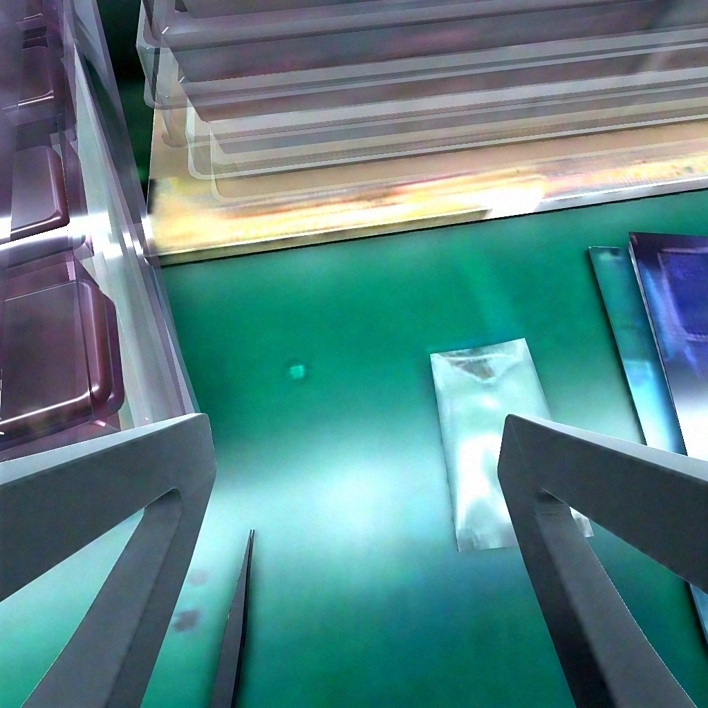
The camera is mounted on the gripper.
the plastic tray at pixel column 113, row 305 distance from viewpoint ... 13.1 cm
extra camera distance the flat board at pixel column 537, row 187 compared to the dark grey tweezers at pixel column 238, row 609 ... 9.5 cm
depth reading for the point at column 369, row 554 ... 17.4 cm
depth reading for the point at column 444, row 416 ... 19.7 cm
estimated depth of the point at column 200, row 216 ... 24.5 cm
